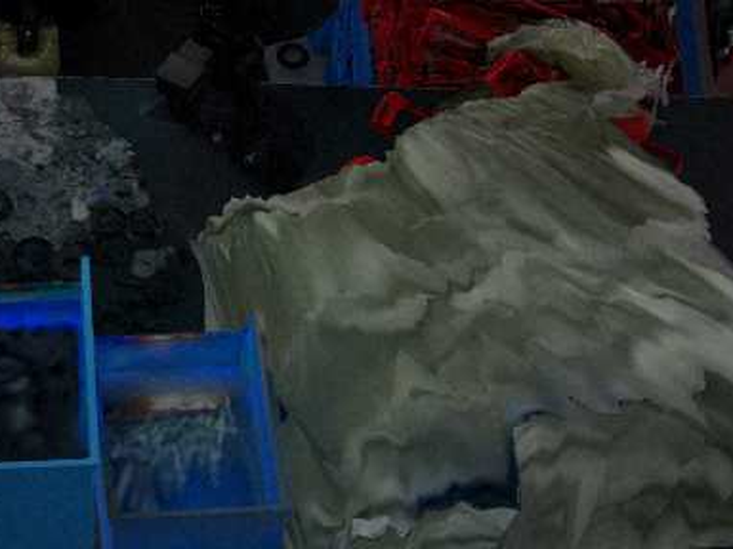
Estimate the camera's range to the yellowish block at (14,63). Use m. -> 4.60 m
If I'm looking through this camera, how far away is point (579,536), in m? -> 4.18 m
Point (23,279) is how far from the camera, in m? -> 4.40 m
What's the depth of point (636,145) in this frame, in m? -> 4.38 m
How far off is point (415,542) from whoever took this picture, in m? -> 3.95 m
